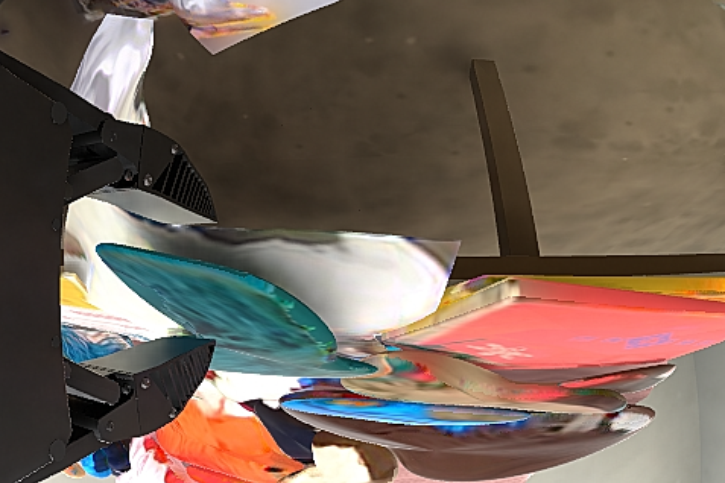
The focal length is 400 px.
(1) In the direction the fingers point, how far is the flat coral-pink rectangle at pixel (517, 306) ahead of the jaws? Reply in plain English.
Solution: It's 2.5 centimeters.
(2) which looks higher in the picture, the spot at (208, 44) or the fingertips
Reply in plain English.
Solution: The spot at (208, 44) is higher in the picture.
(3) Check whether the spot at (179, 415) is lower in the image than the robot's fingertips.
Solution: Yes.
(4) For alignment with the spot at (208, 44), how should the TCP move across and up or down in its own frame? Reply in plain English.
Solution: It's 14.5 centimeters left and 30.0 centimeters up.
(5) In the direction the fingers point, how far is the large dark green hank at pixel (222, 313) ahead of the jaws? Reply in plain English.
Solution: It's 2.2 centimeters.
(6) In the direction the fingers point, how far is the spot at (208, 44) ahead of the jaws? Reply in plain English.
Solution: It's 23.8 centimeters.
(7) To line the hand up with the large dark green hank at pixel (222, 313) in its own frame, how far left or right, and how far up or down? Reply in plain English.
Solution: Shift 0.4 centimeters right and 1.7 centimeters down.
